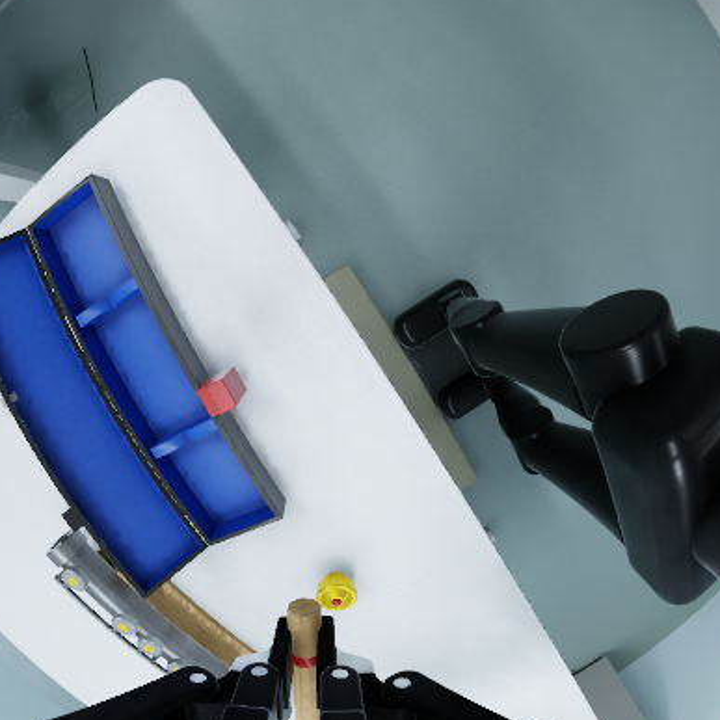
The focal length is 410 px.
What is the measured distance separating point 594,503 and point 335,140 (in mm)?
955

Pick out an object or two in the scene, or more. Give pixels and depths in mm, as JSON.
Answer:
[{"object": "yellow cap", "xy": [337, 583], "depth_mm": 278}, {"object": "case", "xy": [41, 404], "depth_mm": 206}]

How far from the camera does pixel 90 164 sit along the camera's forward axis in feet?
0.71

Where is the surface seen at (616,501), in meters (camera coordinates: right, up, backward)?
(0.260, -0.143, -0.347)

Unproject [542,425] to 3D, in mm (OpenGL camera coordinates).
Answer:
(324, -116, -682)

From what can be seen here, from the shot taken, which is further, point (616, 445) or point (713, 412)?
point (616, 445)

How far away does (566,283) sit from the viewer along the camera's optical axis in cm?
107.1

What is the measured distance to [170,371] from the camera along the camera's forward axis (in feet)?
0.82

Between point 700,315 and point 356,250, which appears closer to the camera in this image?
point 356,250

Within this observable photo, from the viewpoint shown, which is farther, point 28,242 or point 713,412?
point 713,412

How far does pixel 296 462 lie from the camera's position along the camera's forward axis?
10.86 inches

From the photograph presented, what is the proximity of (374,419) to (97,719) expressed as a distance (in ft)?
0.76

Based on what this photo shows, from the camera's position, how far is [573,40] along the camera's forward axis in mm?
904

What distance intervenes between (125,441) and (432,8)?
1.28 metres

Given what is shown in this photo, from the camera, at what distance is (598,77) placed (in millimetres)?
936

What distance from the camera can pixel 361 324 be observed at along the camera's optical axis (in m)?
1.02

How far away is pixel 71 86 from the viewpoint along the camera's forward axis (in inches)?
32.23

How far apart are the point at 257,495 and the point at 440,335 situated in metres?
0.85
